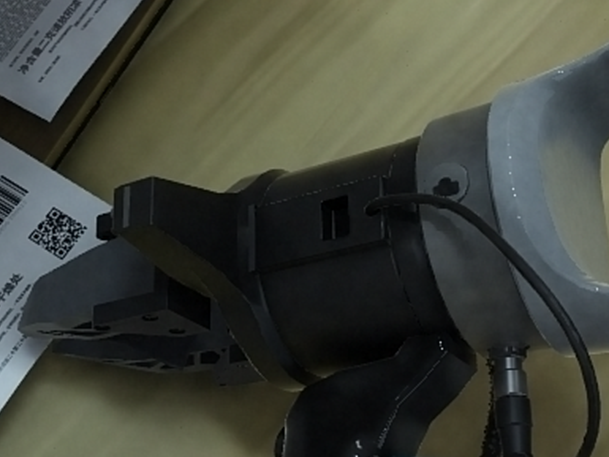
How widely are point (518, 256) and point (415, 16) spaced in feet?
0.847

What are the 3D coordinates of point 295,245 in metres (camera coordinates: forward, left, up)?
(0.354, 0.003, -0.005)

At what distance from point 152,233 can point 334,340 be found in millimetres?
66

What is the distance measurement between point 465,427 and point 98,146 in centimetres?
18.8

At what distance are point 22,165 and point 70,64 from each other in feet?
0.157

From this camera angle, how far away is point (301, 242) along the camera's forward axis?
35.4 cm

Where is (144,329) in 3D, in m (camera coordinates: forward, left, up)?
(0.383, 0.052, -0.033)

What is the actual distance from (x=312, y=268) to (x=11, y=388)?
14.0cm

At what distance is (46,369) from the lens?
0.450 meters

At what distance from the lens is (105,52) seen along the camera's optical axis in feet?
1.618

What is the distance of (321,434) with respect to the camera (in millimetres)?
351

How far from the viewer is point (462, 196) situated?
0.331 metres

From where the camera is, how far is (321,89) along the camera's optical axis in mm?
517

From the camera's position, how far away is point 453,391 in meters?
0.361

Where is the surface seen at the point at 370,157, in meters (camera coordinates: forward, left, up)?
(0.365, -0.020, 0.021)

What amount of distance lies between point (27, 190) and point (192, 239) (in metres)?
0.140

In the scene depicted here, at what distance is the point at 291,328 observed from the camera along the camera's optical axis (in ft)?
1.187

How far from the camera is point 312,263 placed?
0.354 metres
